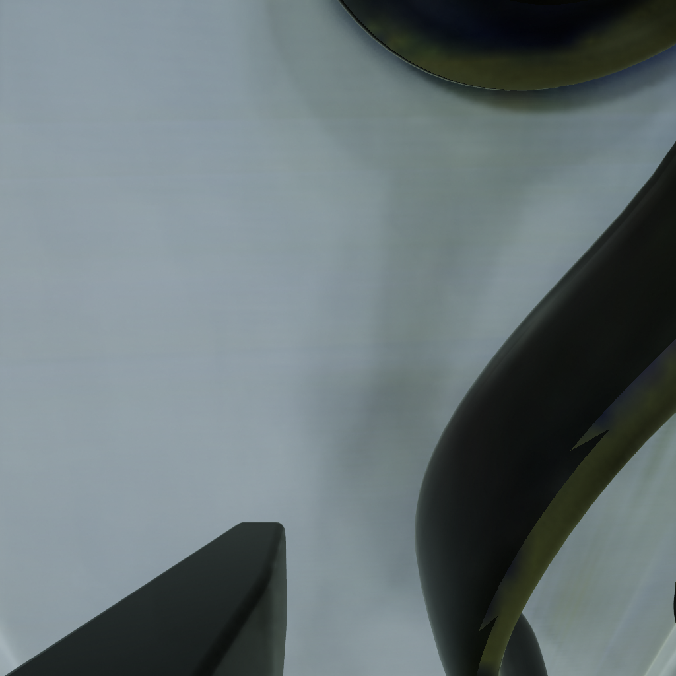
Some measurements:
| viewer distance to the spot at pixel (x=178, y=463) | 138 millimetres |
| the spot at pixel (x=381, y=394) or the spot at pixel (x=503, y=607) nearer camera | The spot at pixel (x=503, y=607) |
| farther target (the spot at pixel (x=344, y=210), the spot at pixel (x=438, y=4)) | The spot at pixel (x=344, y=210) |
| the spot at pixel (x=118, y=207) depth estimate | 103 millimetres |
| spatial distance the spot at pixel (x=178, y=463) to the spot at pixel (x=503, y=607) | 84 millimetres |
